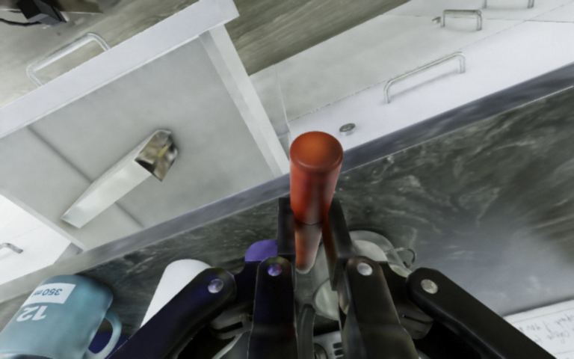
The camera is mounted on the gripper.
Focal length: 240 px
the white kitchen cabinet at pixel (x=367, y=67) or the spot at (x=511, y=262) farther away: white kitchen cabinet at pixel (x=367, y=67)
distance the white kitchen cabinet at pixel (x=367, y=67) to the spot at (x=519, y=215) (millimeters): 348
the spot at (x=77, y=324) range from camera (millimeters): 271
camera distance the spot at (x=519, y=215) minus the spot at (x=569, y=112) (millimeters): 80
